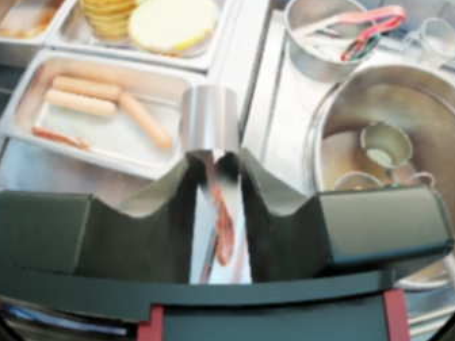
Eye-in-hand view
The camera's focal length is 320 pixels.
Test item: indicate whether the orange sausage at (x=152, y=126) is located left or right of the gripper. Use a full sentence.
Answer:
In the photo, the orange sausage at (x=152, y=126) is found to the left of the gripper.
In the direction the gripper is pointing, how far off is the orange sausage at (x=152, y=126), in cm? Use a full sentence.
Answer:
The forward offset of the orange sausage at (x=152, y=126) from the gripper's fingertips along the gripper's axis is 21.6 centimetres.
How far would the fingers have to move in a straight line to touch point (x=241, y=259), in cm? Use a full sentence.
Answer:
The gap between the jaw tips and point (x=241, y=259) is about 35.8 centimetres.
Depth of point (x=167, y=102) from the viewer, in cm? Use a full sentence.
Answer:
Point (x=167, y=102) appears at a camera distance of 52.2 centimetres.
Give me the fingertip distance to point (x=264, y=123). Give it in cm. Use a full sentence.
Answer:
Measured at the fingertips, my distance to point (x=264, y=123) is 39.6 centimetres.
If you want to line up with point (x=167, y=102), is it a left or a right move? Use a full sentence.
Answer:
Relative to my fingers, point (x=167, y=102) is on my left.
